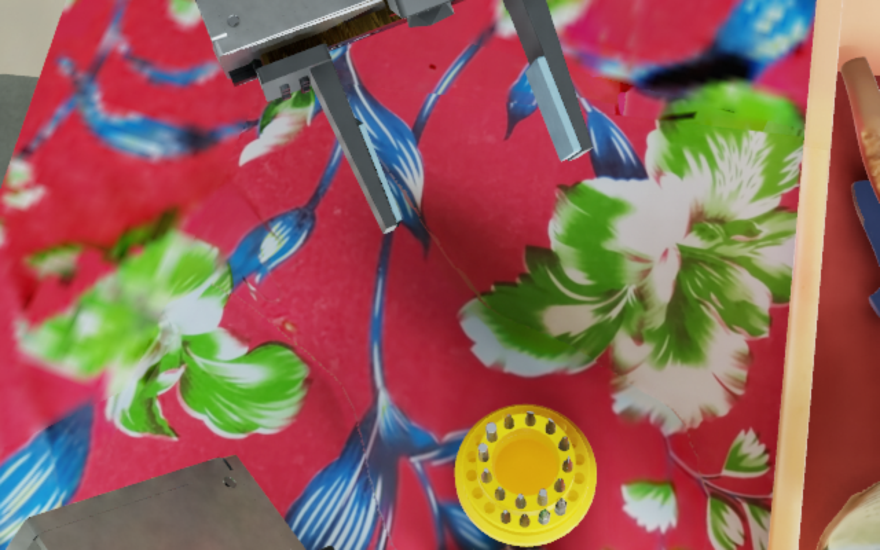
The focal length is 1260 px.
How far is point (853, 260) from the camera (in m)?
0.516
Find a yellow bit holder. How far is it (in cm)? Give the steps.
Position in the image: (543, 446)
Opposite edges: (455, 475), (596, 475)
Apparent span = 596 − 455 = 141 px
True span ≈ 5.5 cm
Depth = focal length × true span / apparent span = 1260 × 5.5 / 141 = 49.1 cm
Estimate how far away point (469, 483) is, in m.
0.486
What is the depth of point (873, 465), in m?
0.484
